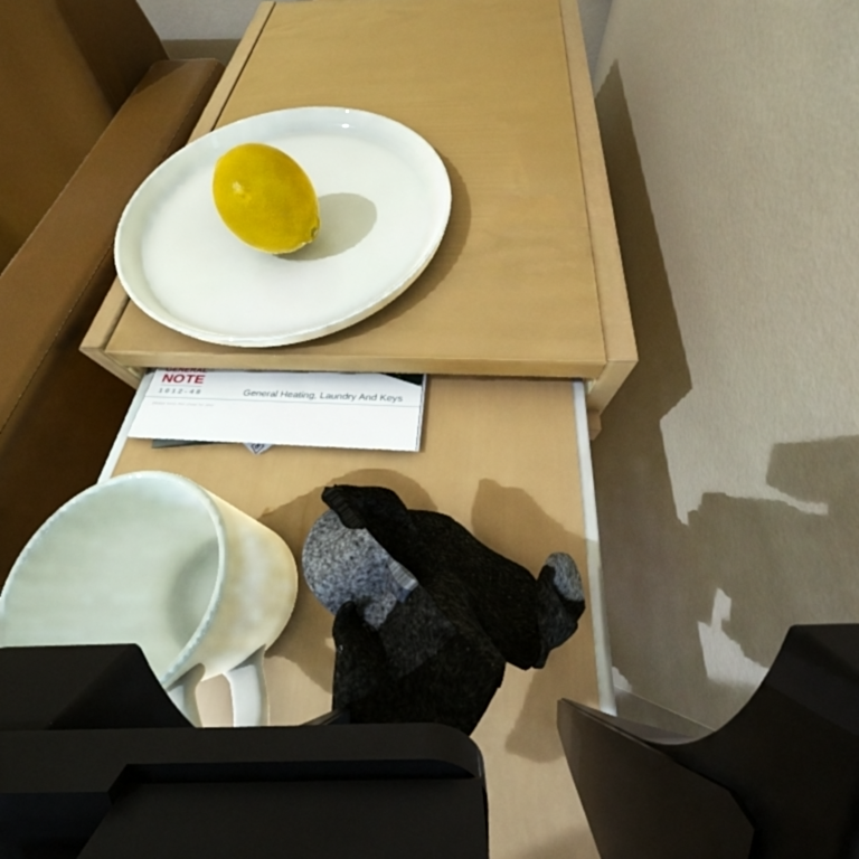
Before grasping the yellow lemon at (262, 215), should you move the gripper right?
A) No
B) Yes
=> A
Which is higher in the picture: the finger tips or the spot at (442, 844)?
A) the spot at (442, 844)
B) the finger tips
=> B
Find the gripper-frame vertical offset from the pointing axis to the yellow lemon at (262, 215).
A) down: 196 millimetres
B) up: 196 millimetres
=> B
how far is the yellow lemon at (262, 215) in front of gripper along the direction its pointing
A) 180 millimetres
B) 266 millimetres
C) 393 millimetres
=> A
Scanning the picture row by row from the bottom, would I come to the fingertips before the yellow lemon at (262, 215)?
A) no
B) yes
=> B
